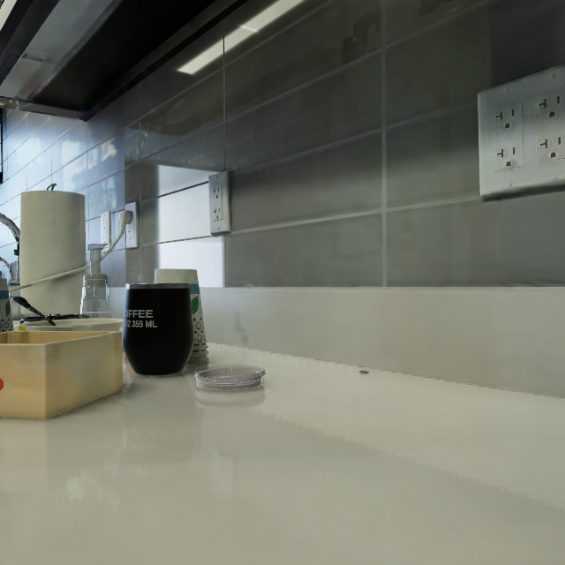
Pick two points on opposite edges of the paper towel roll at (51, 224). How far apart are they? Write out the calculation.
True span ≈ 19.1 cm
Edges: (51, 190), (53, 275)
Apparent span = √((53 − 51)² + (275 − 190)²) = 85 px
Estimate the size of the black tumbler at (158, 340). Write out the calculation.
True span ≈ 11.4 cm
Edges: (158, 283), (158, 375)
Apparent span = 375 − 283 = 92 px
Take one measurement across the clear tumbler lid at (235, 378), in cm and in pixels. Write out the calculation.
True span ≈ 7.5 cm
Edges: (195, 378), (263, 378)
Apparent span = 263 − 195 = 68 px
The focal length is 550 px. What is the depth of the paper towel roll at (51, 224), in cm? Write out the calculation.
Depth = focal length × true span / apparent span = 550 × 19.1 / 85 = 123.6 cm
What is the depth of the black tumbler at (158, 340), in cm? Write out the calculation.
Depth = focal length × true span / apparent span = 550 × 11.4 / 92 = 68.2 cm
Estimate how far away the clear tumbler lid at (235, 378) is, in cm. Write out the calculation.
Depth = focal length × true span / apparent span = 550 × 7.5 / 68 = 60.7 cm
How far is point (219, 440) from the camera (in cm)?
40.3
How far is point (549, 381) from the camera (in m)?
0.540
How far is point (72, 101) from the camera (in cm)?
159.1
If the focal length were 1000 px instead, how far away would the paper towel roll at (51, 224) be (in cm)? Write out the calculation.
Depth = focal length × true span / apparent span = 1000 × 19.1 / 85 = 224.7 cm
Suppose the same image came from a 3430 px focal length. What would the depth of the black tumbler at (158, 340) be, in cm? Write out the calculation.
Depth = focal length × true span / apparent span = 3430 × 11.4 / 92 = 425.0 cm
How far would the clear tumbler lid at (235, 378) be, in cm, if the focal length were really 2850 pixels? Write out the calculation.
Depth = focal length × true span / apparent span = 2850 × 7.5 / 68 = 314.3 cm
